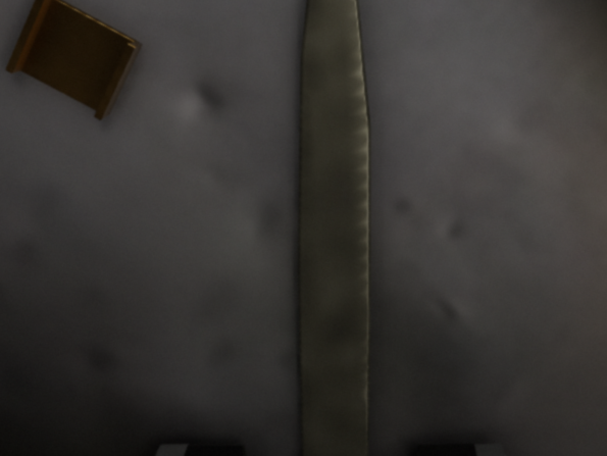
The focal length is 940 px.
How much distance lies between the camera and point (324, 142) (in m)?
0.151

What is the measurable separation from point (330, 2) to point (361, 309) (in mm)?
50

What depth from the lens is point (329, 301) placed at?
15.8cm

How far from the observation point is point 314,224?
0.507 feet

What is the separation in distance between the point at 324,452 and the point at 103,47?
3.05 inches

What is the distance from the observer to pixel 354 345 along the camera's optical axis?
159 millimetres

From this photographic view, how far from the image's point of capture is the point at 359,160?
0.497 ft

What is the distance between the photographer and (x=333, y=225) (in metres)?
0.154

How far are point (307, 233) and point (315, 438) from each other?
0.123 feet

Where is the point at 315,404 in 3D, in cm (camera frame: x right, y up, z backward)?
(0.2, -3.1, -16.3)

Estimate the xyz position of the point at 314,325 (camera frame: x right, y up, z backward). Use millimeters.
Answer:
(2, -17, -159)

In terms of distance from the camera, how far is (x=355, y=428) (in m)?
0.164

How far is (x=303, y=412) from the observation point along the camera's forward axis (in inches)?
6.44

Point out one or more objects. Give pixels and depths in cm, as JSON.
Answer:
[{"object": "flat file", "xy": [343, 350], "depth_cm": 16.0}]

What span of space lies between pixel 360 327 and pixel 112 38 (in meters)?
0.061
